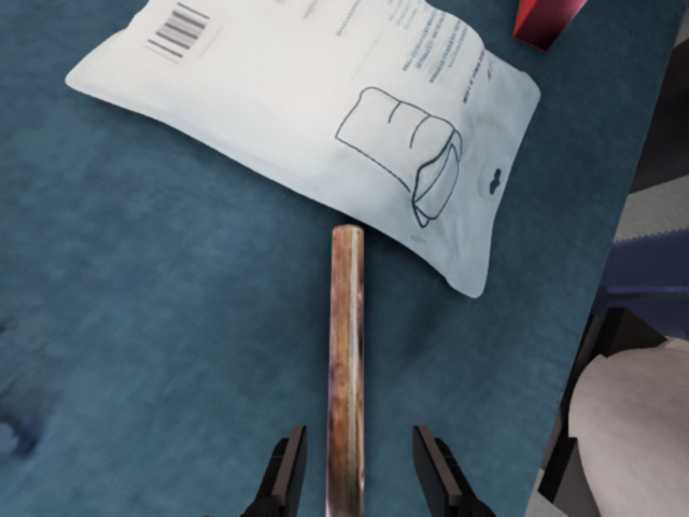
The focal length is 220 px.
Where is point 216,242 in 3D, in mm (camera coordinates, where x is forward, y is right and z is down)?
(170, -98, -12)

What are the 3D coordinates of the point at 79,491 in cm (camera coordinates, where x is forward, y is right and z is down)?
(13.4, -16.0, 14.0)

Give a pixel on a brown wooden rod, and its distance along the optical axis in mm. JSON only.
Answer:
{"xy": [341, 389], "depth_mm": 141}

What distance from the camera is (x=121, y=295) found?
15.5 cm

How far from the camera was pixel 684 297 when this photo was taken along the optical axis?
0.450 meters

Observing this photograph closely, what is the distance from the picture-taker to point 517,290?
0.196m

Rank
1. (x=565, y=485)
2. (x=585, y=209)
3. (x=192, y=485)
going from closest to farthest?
(x=192, y=485)
(x=565, y=485)
(x=585, y=209)

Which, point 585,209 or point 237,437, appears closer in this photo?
point 237,437

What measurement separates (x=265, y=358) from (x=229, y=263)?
75 mm

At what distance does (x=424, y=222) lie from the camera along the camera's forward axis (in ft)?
0.574

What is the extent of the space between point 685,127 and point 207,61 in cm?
60.4

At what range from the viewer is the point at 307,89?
0.502 feet

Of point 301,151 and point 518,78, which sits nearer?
point 301,151

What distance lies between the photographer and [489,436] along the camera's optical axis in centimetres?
17.1

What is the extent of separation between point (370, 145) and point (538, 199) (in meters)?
0.185

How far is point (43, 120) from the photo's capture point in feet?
0.555

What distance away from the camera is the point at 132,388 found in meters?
0.146

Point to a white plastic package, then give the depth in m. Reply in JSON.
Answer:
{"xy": [393, 100], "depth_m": 0.160}

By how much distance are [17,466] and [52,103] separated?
0.816 feet
